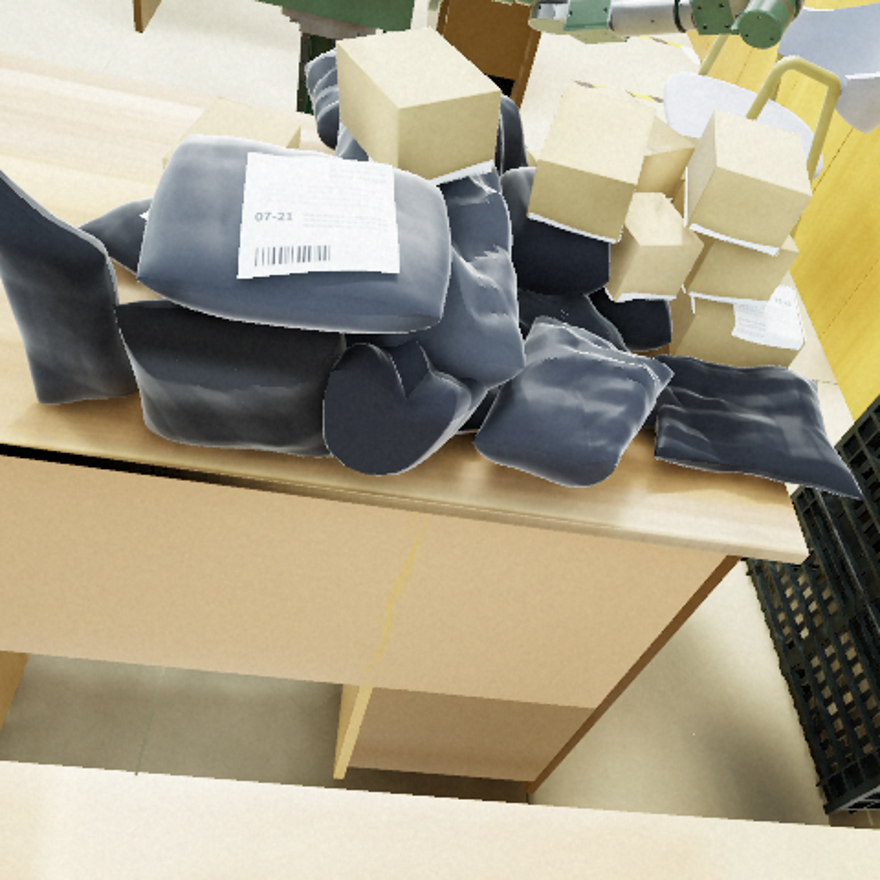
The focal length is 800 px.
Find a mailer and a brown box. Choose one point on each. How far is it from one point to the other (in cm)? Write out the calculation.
Mailer: at (297, 217), depth ≈ 52.9 cm
Brown box: at (734, 191), depth ≈ 72.7 cm
Gap across the image ≈ 36.6 cm
Depth gap = 72.7 - 52.9 = 19.8 cm
Straight-line distance = √(gap across the image² + depth gap²) = √(36.6² + 19.8²) = 41.6 cm
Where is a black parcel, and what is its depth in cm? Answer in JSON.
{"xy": [655, 314], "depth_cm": 81.2}
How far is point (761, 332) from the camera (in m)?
0.810
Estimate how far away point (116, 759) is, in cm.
116.5
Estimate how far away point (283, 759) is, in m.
1.214
